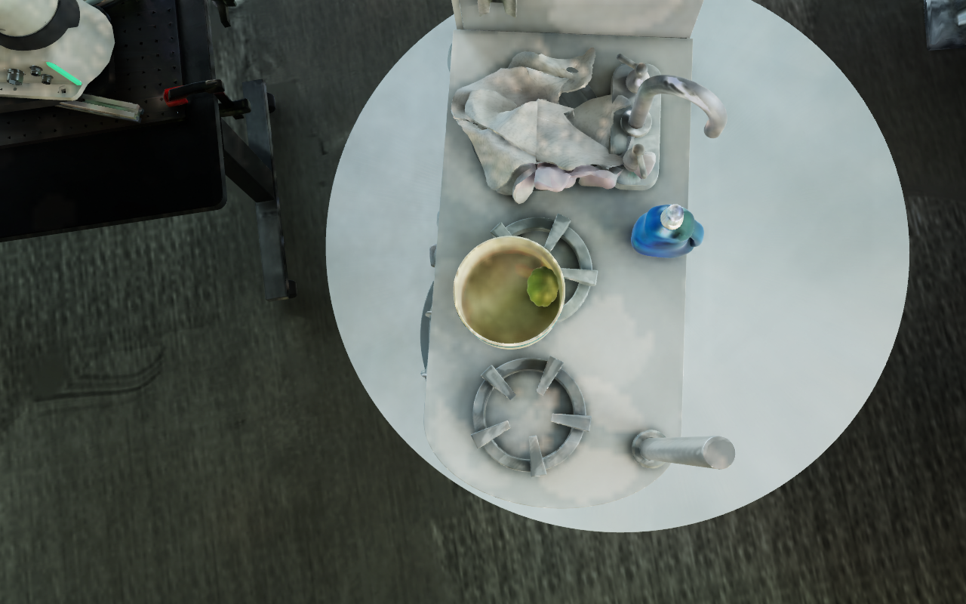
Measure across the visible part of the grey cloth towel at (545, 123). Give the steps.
Real size ≈ 18.1 cm
Opposite edges: (468, 136), (614, 112)
Size in the image = sqrt((614 - 468)^2 + (136 - 112)^2) = 148 px
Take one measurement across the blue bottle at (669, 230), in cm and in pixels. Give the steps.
Real size ≈ 8.0 cm
Opposite edges: (633, 227), (703, 234)
Size in the image = sqrt((703 - 633)^2 + (234 - 227)^2) = 70 px
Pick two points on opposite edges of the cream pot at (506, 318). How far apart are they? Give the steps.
Real size ≈ 12.6 cm
Opposite edges: (469, 252), (549, 331)
Size in the image = sqrt((549 - 469)^2 + (331 - 252)^2) = 112 px
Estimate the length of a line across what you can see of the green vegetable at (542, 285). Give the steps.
Real size ≈ 4.5 cm
Opposite edges: (542, 266), (542, 305)
Size in the image = 305 - 266 = 39 px
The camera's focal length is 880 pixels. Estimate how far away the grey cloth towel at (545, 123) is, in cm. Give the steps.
Distance from the camera = focal length * real size / size in the image = 880 * 18.1 / 148 = 107.6 cm
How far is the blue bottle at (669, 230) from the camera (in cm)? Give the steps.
Distance from the camera = focal length * real size / size in the image = 880 * 8.0 / 70 = 100.6 cm
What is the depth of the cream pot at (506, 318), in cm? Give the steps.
Distance from the camera = focal length * real size / size in the image = 880 * 12.6 / 112 = 99.0 cm
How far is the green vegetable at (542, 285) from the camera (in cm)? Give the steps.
Distance from the camera = focal length * real size / size in the image = 880 * 4.5 / 39 = 101.5 cm
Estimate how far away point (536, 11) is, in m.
1.053
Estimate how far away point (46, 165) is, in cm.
142.5
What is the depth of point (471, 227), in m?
1.066
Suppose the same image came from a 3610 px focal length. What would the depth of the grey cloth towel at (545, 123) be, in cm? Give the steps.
Distance from the camera = focal length * real size / size in the image = 3610 * 18.1 / 148 = 441.5 cm
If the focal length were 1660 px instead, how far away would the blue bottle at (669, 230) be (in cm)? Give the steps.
Distance from the camera = focal length * real size / size in the image = 1660 * 8.0 / 70 = 189.7 cm
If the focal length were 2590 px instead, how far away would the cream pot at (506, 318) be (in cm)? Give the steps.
Distance from the camera = focal length * real size / size in the image = 2590 * 12.6 / 112 = 291.4 cm
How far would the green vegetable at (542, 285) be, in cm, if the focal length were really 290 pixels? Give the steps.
Distance from the camera = focal length * real size / size in the image = 290 * 4.5 / 39 = 33.5 cm
